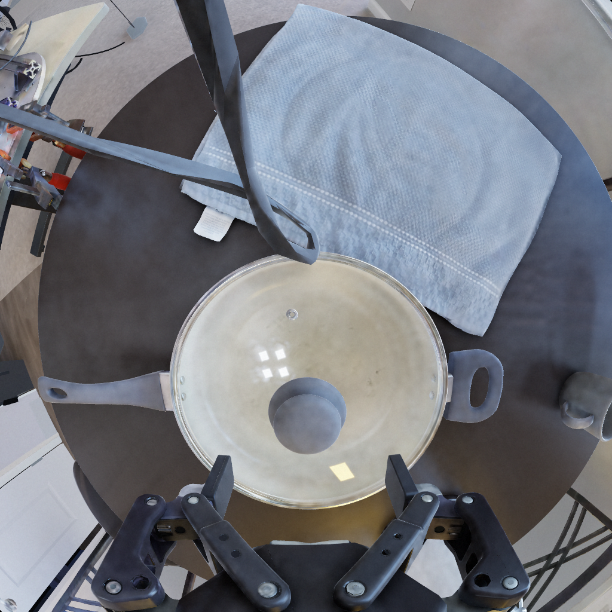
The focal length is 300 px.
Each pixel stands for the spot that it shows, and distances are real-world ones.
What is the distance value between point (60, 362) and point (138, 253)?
0.223m

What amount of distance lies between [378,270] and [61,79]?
2.083ft

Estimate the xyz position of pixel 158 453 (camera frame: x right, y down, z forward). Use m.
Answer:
(-0.207, 0.208, 0.348)

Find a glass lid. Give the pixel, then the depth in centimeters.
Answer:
(345, 402), 24.0 centimeters

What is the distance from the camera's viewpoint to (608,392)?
0.240 metres

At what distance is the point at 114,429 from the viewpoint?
34.5 cm

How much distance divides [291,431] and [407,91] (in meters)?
0.398

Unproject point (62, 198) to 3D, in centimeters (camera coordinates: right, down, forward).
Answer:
(-35.7, -15.8, 31.3)

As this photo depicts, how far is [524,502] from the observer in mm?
362

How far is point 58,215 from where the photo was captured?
315mm

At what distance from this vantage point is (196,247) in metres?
0.321

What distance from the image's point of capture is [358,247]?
0.313 meters

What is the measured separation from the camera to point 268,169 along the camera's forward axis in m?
0.304

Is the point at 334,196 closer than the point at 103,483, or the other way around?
the point at 334,196

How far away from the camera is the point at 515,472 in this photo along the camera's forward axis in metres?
0.353

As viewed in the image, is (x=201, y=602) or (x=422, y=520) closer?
(x=201, y=602)

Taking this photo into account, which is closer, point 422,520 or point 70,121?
point 422,520

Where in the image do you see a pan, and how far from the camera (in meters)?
(140, 394), 0.269 meters

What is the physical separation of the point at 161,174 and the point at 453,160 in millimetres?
358

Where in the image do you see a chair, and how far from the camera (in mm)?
[576,495], 545 mm
